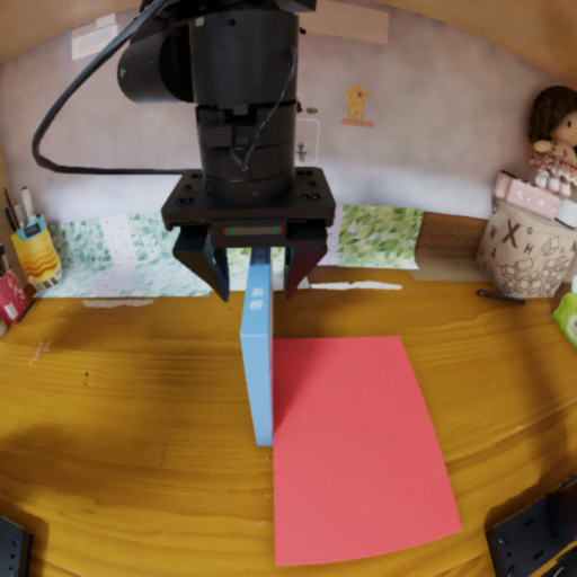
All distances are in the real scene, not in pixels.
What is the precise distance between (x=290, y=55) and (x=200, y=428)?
12.25 inches

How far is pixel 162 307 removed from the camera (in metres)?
0.404

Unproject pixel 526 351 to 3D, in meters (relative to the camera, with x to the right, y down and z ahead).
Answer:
(0.379, 0.099, 0.338)

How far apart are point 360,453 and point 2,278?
57.4 centimetres

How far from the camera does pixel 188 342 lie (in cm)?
35.3

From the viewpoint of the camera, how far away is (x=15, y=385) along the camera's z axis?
0.835ft

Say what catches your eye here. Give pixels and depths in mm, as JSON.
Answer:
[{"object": "pink box", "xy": [548, 202], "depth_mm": 359}, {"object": "yellow pen holder", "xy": [27, 245], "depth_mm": 364}, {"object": "beige fabric storage basket", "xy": [526, 266], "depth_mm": 407}, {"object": "book", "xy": [260, 333], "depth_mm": 152}]

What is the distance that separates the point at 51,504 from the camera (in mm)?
157

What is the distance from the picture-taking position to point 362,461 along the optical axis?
0.703ft

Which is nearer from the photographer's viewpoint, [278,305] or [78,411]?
[78,411]

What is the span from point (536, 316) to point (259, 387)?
54.2 centimetres

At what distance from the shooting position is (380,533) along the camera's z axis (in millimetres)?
160

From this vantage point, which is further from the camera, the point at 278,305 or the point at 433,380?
the point at 278,305

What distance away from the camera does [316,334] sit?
373 mm

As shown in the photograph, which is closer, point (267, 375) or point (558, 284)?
point (267, 375)

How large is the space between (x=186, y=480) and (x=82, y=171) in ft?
0.912

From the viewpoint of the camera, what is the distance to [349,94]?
0.349 meters

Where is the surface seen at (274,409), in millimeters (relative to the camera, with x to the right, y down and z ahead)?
(-13, 116, 257)
